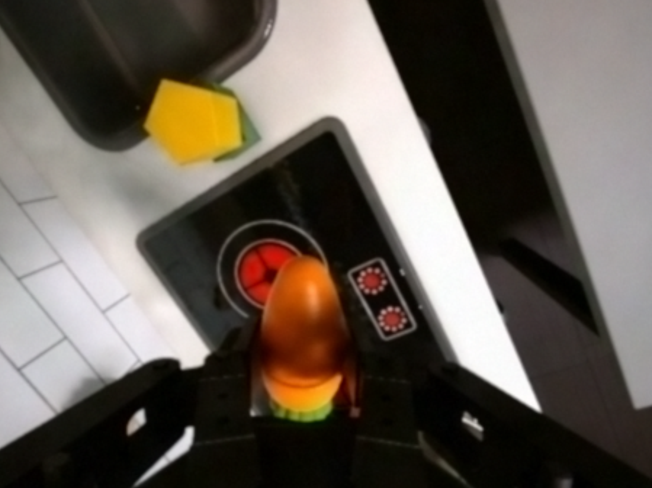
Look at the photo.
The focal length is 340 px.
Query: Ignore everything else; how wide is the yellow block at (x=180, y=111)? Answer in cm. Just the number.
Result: 5.0
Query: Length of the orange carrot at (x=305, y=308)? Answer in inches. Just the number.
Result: 2.0
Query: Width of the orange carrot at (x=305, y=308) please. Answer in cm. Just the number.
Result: 3.1
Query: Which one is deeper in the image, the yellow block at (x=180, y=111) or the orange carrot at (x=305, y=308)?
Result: yellow block
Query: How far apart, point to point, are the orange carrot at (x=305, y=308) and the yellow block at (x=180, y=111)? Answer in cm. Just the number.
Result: 12.1
